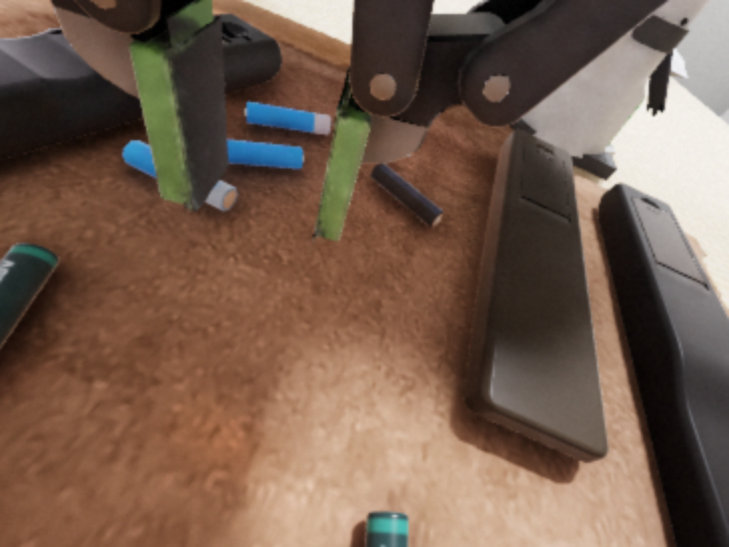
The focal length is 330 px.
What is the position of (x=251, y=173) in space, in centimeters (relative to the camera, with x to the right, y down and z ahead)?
(-5.1, -4.8, 15.9)

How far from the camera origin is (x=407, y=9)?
4.7cm

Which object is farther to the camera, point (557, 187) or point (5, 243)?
point (557, 187)

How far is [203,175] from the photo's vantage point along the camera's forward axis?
0.086m

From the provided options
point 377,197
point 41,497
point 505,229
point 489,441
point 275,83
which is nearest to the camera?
point 41,497

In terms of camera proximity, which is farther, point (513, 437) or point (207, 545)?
point (513, 437)

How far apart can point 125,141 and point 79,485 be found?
0.132 meters

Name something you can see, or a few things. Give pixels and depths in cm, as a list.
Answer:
- remote control [527, 241]: 14.9 cm
- blue battery [303, 121]: 18.1 cm
- black tv remote [675, 345]: 12.6 cm

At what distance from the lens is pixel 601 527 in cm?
9.9

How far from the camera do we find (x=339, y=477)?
0.094 meters

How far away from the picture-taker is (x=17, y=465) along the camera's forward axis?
0.083 m

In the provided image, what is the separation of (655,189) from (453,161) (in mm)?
468

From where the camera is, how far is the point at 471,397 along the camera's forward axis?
0.347ft

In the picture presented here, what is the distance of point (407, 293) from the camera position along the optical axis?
137 millimetres

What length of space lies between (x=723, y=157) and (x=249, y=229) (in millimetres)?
1123

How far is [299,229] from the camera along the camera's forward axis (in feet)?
0.475

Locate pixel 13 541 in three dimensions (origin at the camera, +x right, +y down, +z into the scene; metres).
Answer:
(-0.069, 0.053, 0.076)

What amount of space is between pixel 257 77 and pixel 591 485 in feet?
0.814
